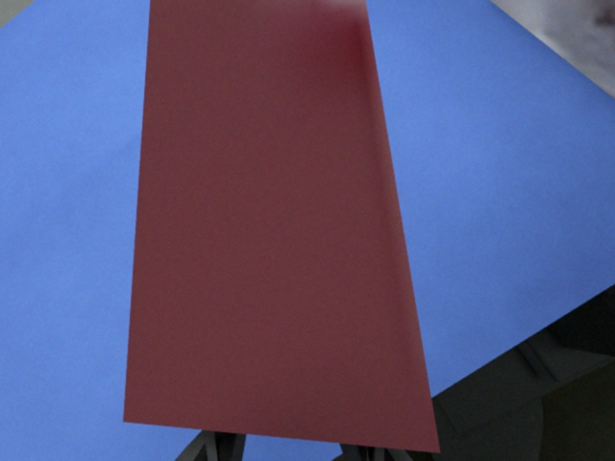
What's the range from the camera to the red box at (280, 127)? I need it in millimeters.

approx. 108 mm

Is the camera more than 55 mm away from the spot at (195, 155)? Return a boolean.

true

What's the distance from my viewpoint to the spot at (174, 76)? I need it in millimeters.

approx. 121 mm

From the camera, how far is the spot at (447, 434)? I need it in millimeters.

approx. 753 mm

Find the distance between the spot at (199, 109) and the camera. I need it in millimeters.

approx. 116 mm

Depth reading at the spot at (314, 5)? I need it in millimeters.

approx. 118 mm

Are the camera and the spot at (263, 272) separated by more than 42 mm? Return a boolean.

true

Taking 40 mm as the threshold, is the spot at (309, 304) beyond it from the camera? Return a boolean.

true

